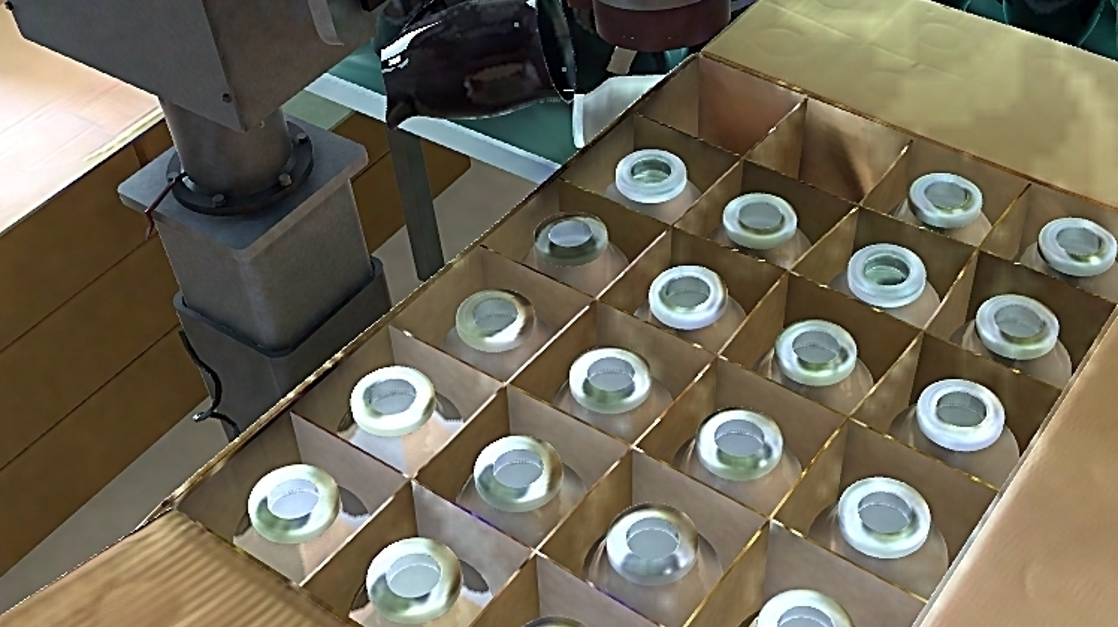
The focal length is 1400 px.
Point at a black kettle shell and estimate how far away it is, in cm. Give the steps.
Pixel: (502, 76)
Opposite edges: (381, 66), (572, 42)
Apparent span = √((572 - 381)² + (66 - 42)²) = 193 px
Physical span ≈ 21.2 cm
Distance = focal length × physical span / apparent span = 1400 × 21.2 / 193 = 153.8 cm
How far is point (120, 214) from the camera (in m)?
2.080
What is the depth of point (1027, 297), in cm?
103.6
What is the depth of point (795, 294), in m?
1.073
